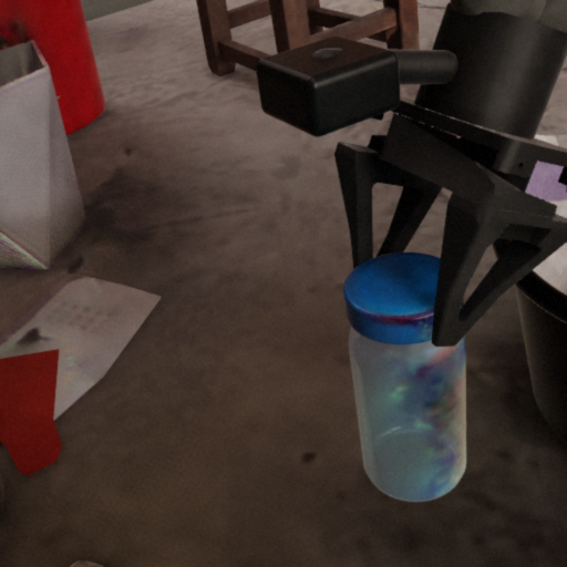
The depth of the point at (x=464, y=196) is 28.7 cm.
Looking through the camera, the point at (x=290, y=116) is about 26.8 cm away.
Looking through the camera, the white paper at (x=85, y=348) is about 66.3 cm away.
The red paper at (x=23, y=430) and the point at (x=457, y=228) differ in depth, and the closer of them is the point at (x=457, y=228).
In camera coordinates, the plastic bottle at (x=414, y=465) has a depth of 37.8 cm.
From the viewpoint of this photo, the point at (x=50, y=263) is 79.1 cm away.
